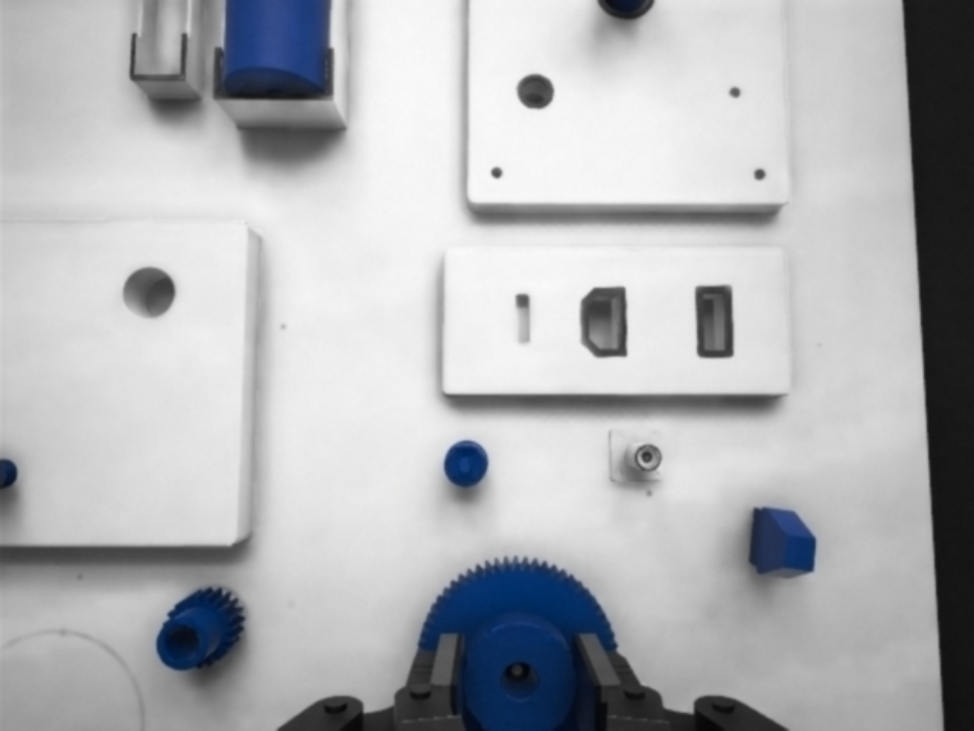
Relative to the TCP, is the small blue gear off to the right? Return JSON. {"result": false}
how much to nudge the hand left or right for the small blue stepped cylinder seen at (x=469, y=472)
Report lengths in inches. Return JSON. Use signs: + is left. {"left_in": 0.6}
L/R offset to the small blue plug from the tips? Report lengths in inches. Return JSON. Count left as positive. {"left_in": -3.1}
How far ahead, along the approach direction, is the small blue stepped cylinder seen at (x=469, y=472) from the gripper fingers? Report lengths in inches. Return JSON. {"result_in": 0.6}
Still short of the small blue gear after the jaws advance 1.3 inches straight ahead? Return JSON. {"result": false}
